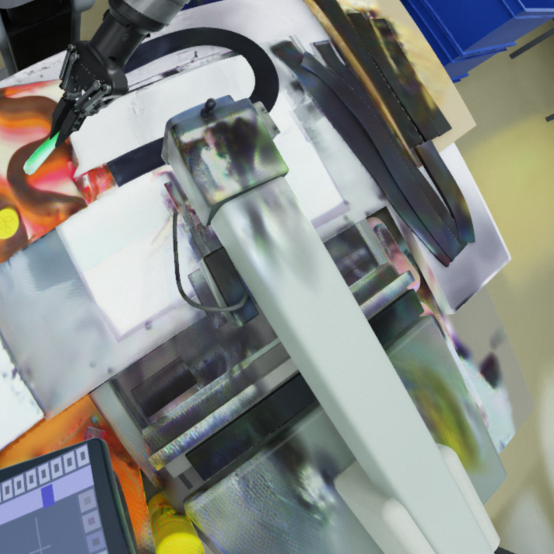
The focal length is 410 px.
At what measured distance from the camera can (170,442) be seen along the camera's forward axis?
579 millimetres

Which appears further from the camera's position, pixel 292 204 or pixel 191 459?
pixel 191 459

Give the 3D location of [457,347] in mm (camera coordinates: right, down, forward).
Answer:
(459, 178, 967)

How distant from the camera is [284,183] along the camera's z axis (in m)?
0.487

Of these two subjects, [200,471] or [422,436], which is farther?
[200,471]

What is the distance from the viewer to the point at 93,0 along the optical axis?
0.718 metres

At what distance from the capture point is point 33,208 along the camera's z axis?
0.580m

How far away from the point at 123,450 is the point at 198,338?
0.236m

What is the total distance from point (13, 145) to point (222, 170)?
41.5cm

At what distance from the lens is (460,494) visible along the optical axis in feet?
1.688

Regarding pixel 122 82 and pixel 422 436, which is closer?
pixel 122 82

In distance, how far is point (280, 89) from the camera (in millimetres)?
788

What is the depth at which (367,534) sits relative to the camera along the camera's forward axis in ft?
2.161

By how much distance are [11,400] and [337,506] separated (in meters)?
0.583

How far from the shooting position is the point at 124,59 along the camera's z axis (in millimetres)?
376

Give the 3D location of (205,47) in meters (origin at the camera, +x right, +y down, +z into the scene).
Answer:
(-0.155, -0.464, 0.744)

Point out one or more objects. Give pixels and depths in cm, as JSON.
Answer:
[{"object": "control screen", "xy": [19, 553], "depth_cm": 34.1}, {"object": "yellow cylinder", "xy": [176, 531], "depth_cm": 53.2}]

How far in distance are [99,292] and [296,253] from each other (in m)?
0.345
